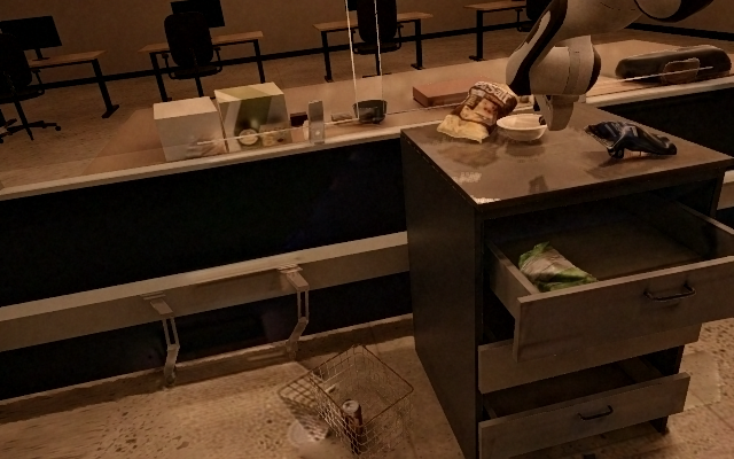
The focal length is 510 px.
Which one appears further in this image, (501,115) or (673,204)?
(501,115)

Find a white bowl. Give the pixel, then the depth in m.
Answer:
[516,130], 1.369 m

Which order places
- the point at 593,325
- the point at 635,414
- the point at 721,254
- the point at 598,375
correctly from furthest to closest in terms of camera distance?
the point at 598,375
the point at 635,414
the point at 721,254
the point at 593,325

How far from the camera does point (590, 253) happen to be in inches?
50.47

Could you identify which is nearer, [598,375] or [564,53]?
[564,53]

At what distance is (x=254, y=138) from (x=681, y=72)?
5.693ft

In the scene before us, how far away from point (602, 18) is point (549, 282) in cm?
52.1

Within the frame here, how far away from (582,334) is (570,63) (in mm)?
537

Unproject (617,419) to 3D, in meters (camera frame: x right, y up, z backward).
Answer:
(0.703, -0.532, -1.443)

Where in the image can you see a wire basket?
(337, 384)

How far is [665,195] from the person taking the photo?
132.3 cm

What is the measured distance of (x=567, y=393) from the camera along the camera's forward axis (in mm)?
1552

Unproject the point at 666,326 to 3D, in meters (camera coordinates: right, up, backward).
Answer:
(0.616, -0.199, -1.058)

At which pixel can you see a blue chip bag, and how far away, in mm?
(621, 146), 1187 mm

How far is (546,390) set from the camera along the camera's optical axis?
156.8 centimetres

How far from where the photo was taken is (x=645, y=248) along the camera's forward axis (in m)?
1.276

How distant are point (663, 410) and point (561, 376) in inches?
11.12

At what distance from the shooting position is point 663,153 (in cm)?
118.9

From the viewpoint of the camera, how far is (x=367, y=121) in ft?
6.886

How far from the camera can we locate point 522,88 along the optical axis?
105.3 centimetres
